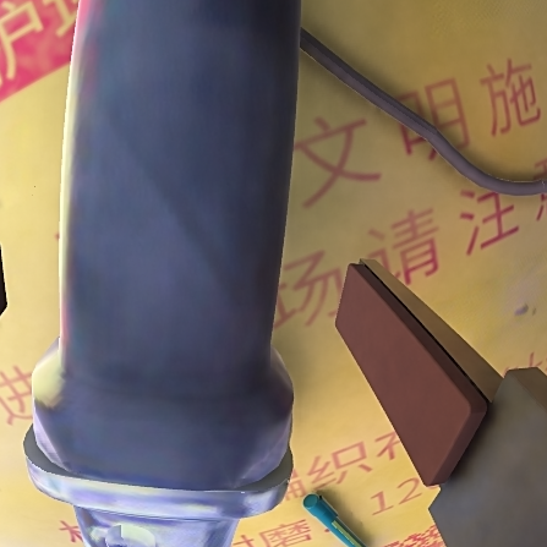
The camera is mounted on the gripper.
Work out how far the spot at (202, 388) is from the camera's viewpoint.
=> 8.9 cm
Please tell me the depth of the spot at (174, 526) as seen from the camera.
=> 10.2 cm
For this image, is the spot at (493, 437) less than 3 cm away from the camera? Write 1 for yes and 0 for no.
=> 0
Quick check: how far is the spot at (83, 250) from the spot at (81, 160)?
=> 1.9 cm
